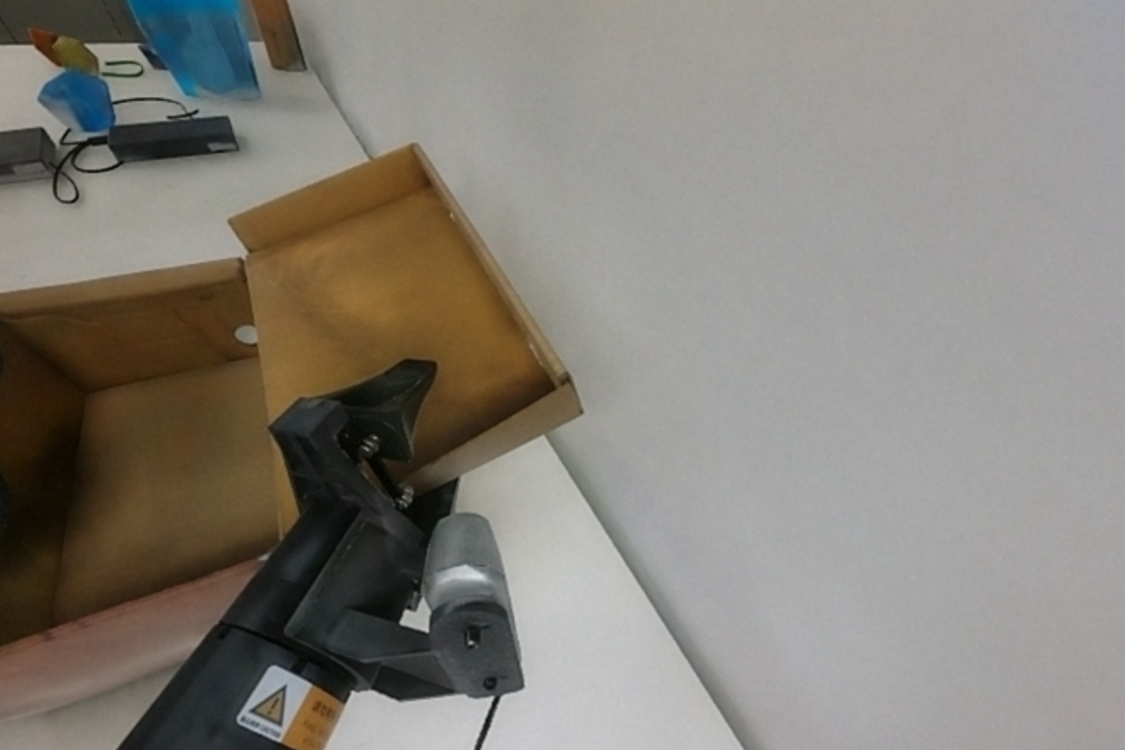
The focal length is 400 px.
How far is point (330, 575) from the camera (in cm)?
14.1
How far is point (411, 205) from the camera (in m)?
0.405
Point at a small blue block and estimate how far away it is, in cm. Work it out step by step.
Position in the image: (79, 108)
Edge pixels: (67, 127), (93, 76)
Span in the image = sqrt((93 - 67)**2 + (127 - 76)**2) = 57 px
True span ~ 10.9 cm
Distance = focal length * true span / span in the image = 400 * 10.9 / 57 = 76.5 cm
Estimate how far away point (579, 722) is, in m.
0.308
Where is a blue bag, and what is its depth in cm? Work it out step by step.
Position in the image: (207, 66)
Edge pixels: (151, 43), (243, 21)
Span in the image = sqrt((243 - 151)**2 + (43 - 21)**2) = 95 px
True span ~ 19.6 cm
Distance = focal length * true span / span in the image = 400 * 19.6 / 95 = 82.5 cm
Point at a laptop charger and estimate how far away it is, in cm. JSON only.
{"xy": [128, 142], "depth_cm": 70.3}
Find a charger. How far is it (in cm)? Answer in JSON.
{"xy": [17, 163], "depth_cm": 63.7}
